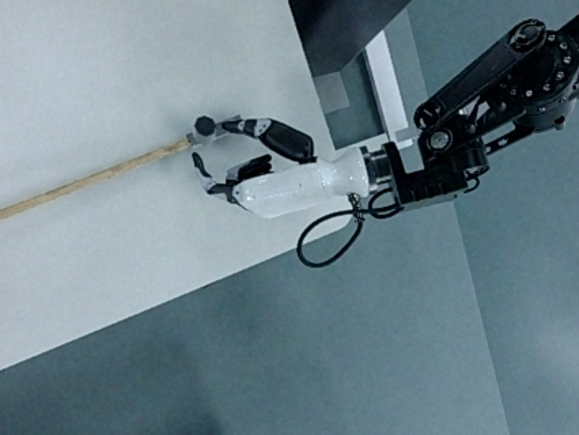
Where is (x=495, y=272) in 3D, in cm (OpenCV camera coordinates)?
(113.5, 30.1, 155.3)

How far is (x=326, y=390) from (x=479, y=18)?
1899 millimetres

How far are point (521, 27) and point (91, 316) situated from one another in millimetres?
508

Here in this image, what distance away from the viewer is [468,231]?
59.05 inches

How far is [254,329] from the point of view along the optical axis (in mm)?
1303

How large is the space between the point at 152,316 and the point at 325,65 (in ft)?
3.61

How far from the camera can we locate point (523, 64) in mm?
231

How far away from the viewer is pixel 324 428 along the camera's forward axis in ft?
4.58

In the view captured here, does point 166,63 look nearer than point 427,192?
No

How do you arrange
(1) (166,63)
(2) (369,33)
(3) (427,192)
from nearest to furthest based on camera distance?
1. (3) (427,192)
2. (1) (166,63)
3. (2) (369,33)

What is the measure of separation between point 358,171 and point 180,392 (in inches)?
50.82

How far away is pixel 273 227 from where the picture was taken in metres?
0.43

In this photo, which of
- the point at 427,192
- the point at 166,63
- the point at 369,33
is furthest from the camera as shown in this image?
the point at 369,33

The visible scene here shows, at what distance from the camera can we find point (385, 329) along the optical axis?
143.2 centimetres

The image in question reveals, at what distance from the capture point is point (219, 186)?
32.5cm

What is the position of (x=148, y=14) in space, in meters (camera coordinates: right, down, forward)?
(-0.151, -0.230, 0.384)

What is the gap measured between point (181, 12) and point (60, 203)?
0.26 meters

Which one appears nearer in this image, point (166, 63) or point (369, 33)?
point (166, 63)

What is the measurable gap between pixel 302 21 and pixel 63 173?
65.2 centimetres

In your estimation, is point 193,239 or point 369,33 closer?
point 193,239

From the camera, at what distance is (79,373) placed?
118.3cm

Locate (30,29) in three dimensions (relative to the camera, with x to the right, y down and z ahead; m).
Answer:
(-0.259, -0.194, 0.364)

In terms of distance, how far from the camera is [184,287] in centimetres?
40.9
